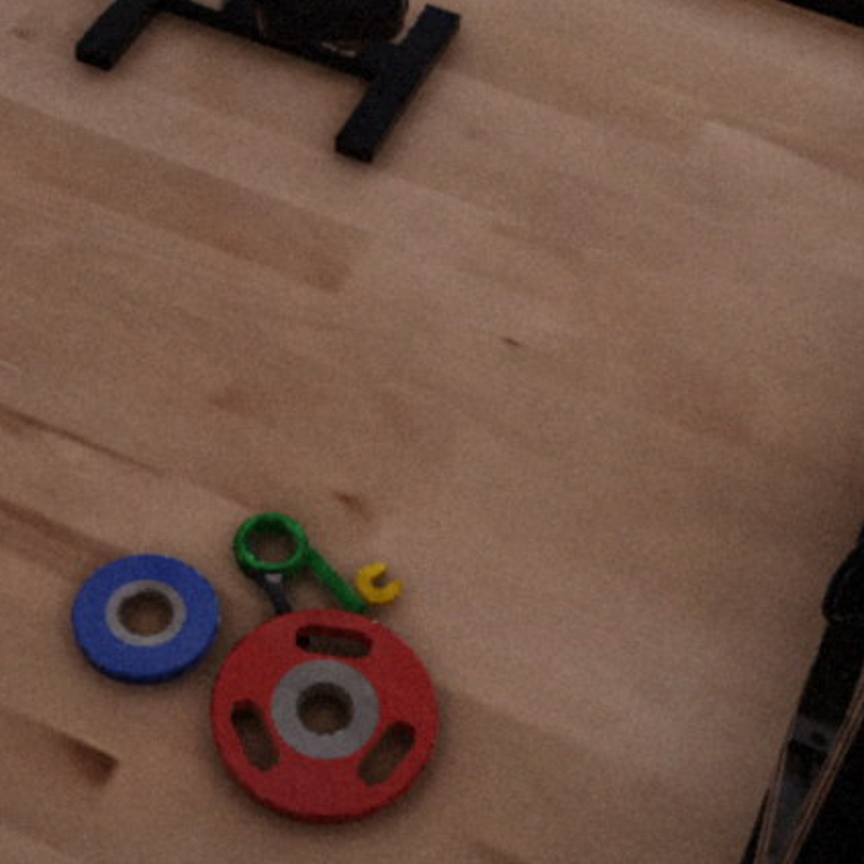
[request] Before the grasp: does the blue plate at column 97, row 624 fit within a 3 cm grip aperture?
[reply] no
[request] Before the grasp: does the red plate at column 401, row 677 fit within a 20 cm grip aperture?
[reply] yes
